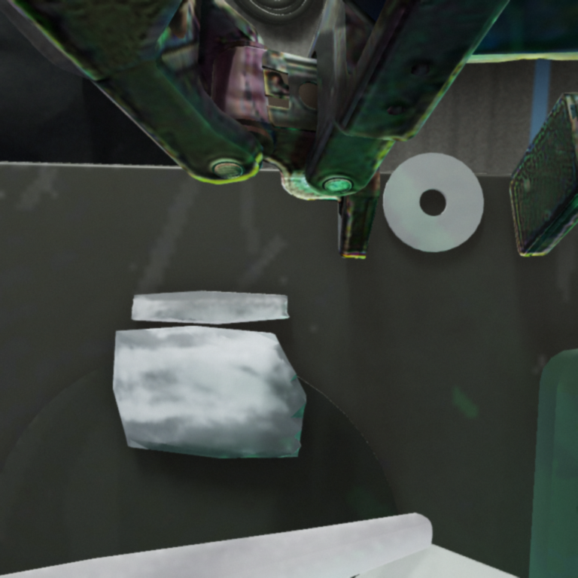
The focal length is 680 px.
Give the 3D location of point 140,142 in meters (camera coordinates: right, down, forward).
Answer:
(-0.167, -0.165, 0.762)

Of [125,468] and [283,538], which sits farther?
[125,468]

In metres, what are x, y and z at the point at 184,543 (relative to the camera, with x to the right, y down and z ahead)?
(-0.027, 0.066, 0.177)

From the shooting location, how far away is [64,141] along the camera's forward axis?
0.734 metres

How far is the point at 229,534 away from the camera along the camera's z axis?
0.176m

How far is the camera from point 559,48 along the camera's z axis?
9.3 centimetres

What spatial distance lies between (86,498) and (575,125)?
0.482ft

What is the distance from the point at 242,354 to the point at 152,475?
0.136ft

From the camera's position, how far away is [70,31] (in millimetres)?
85

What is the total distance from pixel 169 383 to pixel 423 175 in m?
0.083

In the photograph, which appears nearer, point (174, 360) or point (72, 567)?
point (72, 567)

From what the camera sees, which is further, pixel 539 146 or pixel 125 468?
pixel 125 468

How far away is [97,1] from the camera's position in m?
0.080

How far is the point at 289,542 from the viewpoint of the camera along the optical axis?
7.3 centimetres

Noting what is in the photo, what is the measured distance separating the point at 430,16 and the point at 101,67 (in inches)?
1.73

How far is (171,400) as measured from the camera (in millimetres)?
168

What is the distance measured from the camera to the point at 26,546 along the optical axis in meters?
0.180
